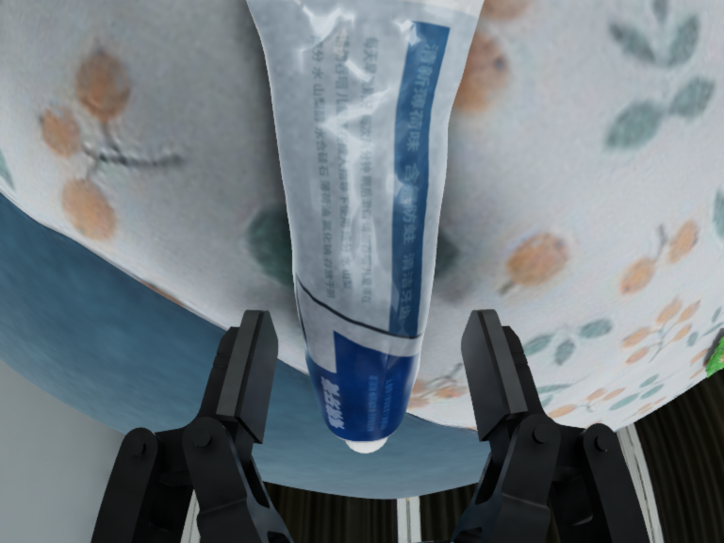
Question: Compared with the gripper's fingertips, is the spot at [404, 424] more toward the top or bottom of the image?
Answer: bottom

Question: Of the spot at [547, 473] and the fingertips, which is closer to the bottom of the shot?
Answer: the spot at [547, 473]

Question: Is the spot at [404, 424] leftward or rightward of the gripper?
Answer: right

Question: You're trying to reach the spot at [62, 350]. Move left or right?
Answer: left

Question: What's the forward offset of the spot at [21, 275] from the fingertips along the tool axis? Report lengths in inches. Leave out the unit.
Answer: 0.7

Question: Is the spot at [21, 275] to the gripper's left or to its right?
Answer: left

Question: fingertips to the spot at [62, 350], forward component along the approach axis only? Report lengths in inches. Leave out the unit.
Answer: 0.7

